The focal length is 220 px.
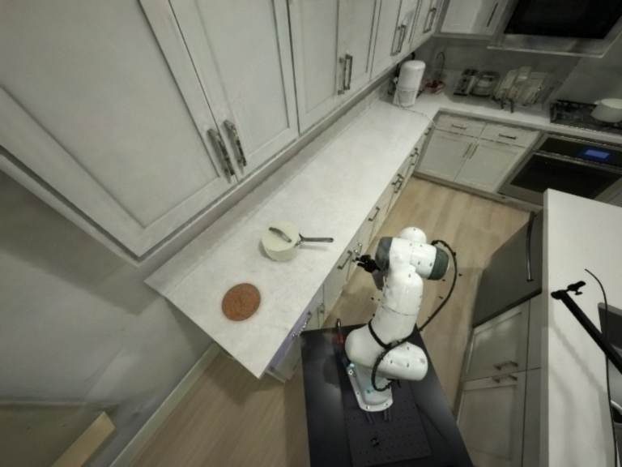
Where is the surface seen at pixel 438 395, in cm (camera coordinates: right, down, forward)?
(55.0, 69.6, 93.3)

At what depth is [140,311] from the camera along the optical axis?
3.380 ft

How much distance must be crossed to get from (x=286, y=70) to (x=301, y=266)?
853 millimetres

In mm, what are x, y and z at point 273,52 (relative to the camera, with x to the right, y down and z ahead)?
(-122, -586, 700)

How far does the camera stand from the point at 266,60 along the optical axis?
27.17 inches

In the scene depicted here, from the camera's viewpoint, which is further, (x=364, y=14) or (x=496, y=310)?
(x=496, y=310)

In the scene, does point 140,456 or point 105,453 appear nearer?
point 105,453

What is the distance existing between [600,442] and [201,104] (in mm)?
1602

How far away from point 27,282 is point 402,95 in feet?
9.479

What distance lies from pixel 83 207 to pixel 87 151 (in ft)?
0.385

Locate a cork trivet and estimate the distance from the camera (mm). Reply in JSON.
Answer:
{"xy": [237, 297], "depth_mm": 1060}

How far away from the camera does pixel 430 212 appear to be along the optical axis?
8.677ft

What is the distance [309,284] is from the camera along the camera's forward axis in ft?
3.590

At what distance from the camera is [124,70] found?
43.0 centimetres

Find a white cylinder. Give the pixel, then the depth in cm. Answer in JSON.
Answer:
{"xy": [403, 93], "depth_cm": 223.4}

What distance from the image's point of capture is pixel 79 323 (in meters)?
0.831

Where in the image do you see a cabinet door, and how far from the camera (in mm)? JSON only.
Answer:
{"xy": [502, 350], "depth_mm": 1265}

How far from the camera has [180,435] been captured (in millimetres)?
1470

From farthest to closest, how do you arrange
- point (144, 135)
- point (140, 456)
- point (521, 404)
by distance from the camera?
point (140, 456)
point (521, 404)
point (144, 135)

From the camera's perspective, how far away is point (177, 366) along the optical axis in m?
1.425
